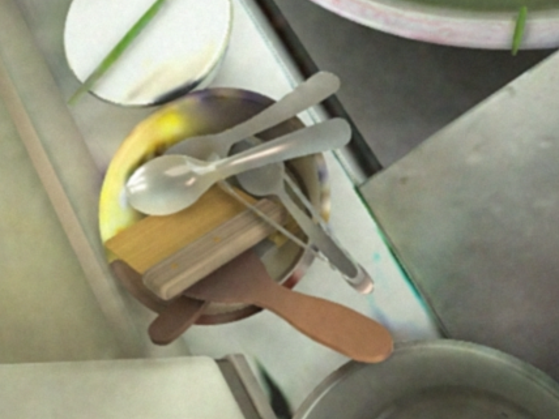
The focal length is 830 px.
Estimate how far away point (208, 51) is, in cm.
62.0
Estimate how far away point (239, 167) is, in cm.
59.8
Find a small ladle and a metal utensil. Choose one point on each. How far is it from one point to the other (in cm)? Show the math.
Small ladle: pixel (146, 187), depth ≈ 63.2 cm
Metal utensil: pixel (272, 114), depth ≈ 58.5 cm
Difference in the image plane ≈ 10.7 cm
Depth difference = 63.2 - 58.5 = 4.7 cm
Distance = √(difference in the image plane² + depth difference²) = √(10.7² + 4.7²) = 11.7 cm
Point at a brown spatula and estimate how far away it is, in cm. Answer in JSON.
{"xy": [346, 324], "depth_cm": 50.1}
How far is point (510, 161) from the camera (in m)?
0.58
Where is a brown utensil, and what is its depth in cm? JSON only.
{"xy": [171, 316], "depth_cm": 56.0}
